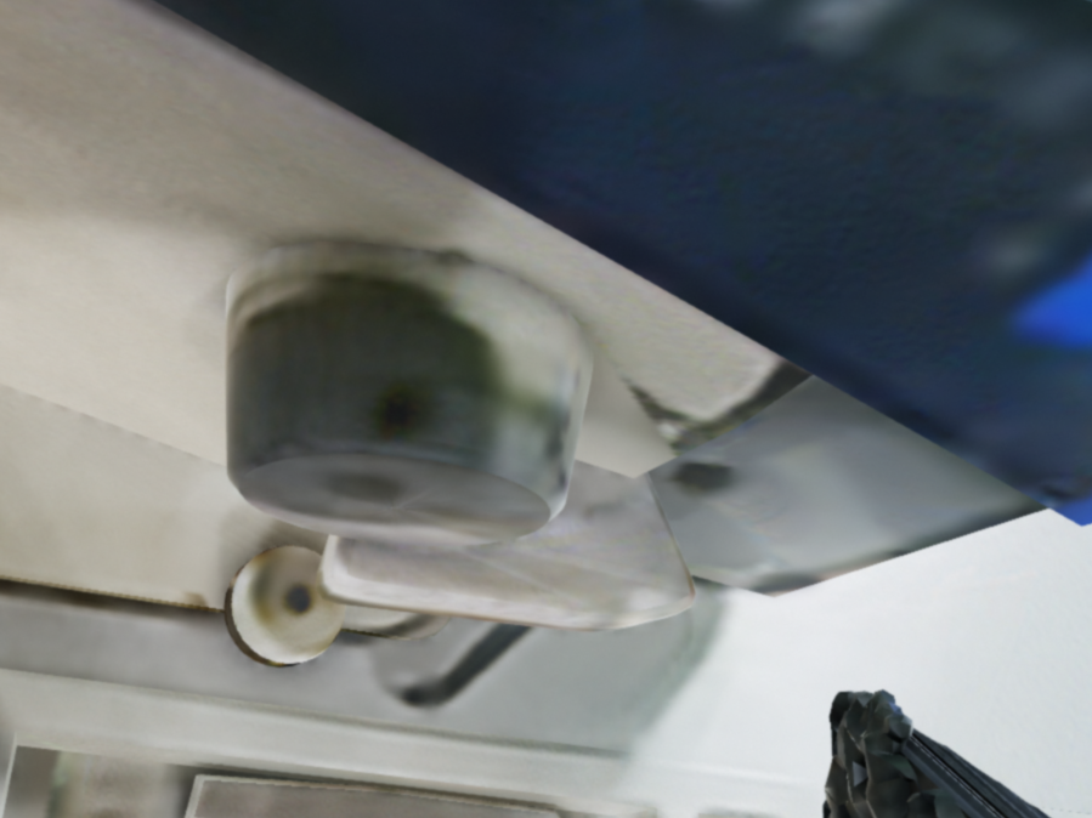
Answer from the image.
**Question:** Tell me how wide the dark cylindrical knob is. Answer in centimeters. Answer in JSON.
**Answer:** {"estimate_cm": 5.0}

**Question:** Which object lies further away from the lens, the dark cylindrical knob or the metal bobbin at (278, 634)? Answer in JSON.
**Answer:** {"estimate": "metal bobbin"}

